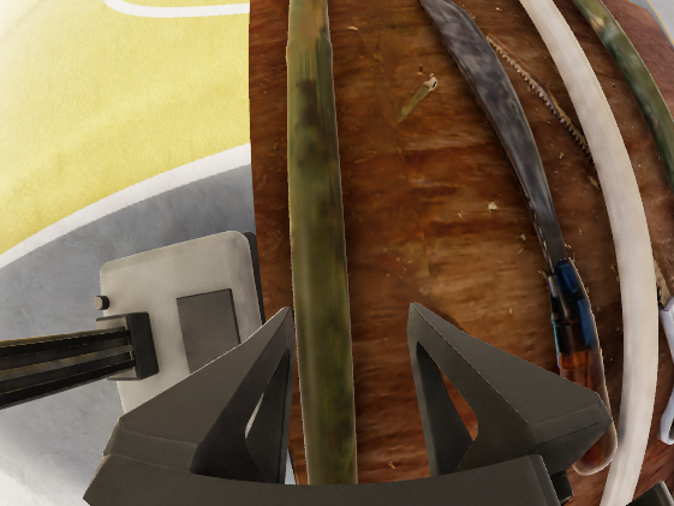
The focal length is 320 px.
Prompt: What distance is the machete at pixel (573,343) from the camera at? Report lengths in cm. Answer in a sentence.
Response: The distance between the lens and the machete at pixel (573,343) is 12.9 centimeters.

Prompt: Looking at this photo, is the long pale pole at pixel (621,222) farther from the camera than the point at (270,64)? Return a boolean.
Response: False

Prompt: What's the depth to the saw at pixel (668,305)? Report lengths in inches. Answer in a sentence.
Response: The distance between the lens and the saw at pixel (668,305) is 5.3 inches.

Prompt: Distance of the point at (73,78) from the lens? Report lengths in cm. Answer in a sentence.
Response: The camera is separated from the point at (73,78) by 105.5 centimeters.

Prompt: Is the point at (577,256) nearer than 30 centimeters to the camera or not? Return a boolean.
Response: True

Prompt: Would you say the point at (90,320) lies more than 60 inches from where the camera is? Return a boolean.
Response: False

